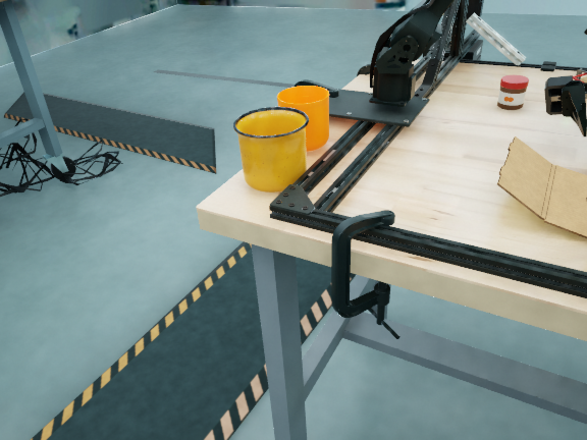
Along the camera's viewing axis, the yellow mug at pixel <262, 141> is 27.6 inches out.
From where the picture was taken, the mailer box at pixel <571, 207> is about 26.1 inches away.
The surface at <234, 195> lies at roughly 29.8 inches from the camera.
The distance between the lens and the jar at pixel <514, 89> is 36.6 inches.
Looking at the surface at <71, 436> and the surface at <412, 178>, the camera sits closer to the surface at <412, 178>.
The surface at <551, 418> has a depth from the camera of 53.4 inches.
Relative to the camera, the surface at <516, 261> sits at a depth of 22.6 inches.
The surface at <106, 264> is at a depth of 78.3 inches.
